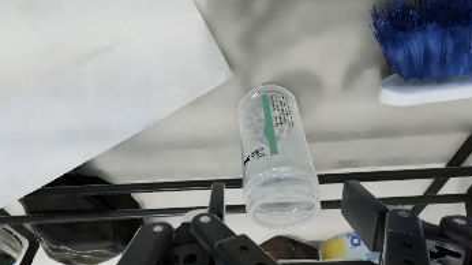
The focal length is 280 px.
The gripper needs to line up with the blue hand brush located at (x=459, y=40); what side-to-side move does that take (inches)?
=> 3.7 in right
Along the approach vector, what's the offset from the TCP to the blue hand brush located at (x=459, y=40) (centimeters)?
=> approximately 1.2 cm
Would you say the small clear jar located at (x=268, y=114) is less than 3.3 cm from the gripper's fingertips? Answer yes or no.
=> no
